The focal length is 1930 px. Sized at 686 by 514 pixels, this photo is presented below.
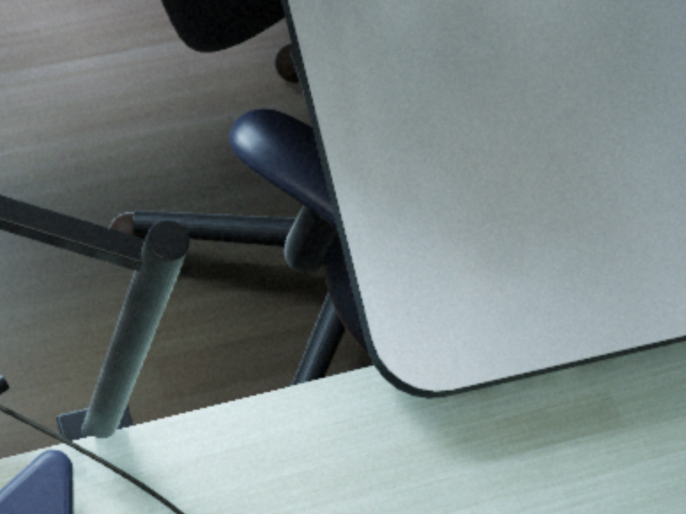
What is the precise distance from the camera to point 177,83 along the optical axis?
8.926 ft

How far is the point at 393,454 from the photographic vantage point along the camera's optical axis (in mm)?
1851

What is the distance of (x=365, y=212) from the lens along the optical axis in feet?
6.195

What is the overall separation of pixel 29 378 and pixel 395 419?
0.791 m

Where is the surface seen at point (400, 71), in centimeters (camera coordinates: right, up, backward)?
(5.7, 18.6, -195.7)

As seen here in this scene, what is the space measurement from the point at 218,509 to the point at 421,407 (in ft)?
0.750

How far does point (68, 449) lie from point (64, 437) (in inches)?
1.39

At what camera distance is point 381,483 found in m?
1.838

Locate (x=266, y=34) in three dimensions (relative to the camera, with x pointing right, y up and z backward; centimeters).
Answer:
(-11.1, 31.9, -278.2)

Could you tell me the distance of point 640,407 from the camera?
1929 millimetres

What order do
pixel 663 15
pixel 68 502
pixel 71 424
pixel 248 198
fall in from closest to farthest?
1. pixel 68 502
2. pixel 71 424
3. pixel 663 15
4. pixel 248 198

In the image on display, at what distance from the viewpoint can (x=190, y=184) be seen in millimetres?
2666

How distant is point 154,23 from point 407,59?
863mm

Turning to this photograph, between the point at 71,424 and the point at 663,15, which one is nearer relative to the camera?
the point at 71,424

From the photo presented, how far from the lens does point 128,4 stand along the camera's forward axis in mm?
2751

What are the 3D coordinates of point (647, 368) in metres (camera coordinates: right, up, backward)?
(0.302, -0.111, -1.947)

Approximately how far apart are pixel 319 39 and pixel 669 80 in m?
0.366

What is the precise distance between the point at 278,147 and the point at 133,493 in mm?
423

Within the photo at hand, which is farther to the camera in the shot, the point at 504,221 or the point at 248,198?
the point at 248,198

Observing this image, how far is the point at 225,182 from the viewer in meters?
2.679

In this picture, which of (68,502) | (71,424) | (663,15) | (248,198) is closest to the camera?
(68,502)

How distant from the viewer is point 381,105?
1.937 metres
